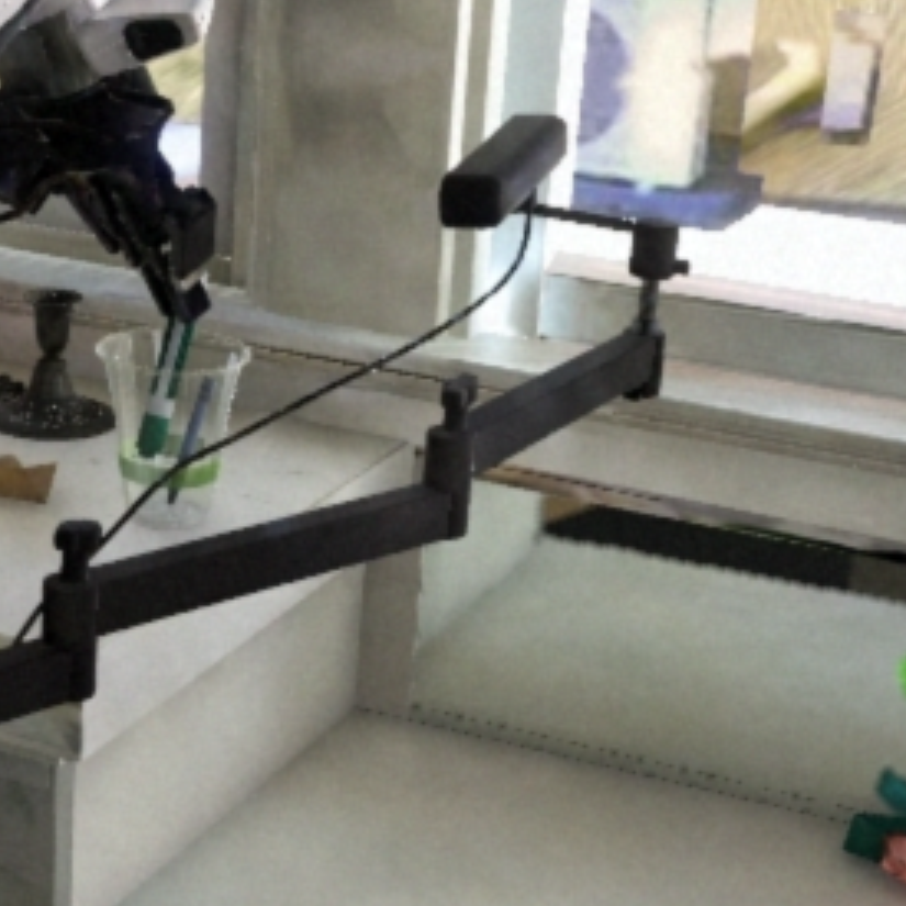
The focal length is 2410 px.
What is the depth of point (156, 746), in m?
1.481
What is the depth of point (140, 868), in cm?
149.5
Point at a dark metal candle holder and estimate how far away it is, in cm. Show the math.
Pixel: (57, 387)
Opposite edges: (49, 290), (49, 441)
Apparent size = 441 - 290 = 151 px
Real size: about 10.7 cm
Depth = focal length * real size / apparent size = 2410 * 10.7 / 151 = 170.8 cm
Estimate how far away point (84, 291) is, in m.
1.725
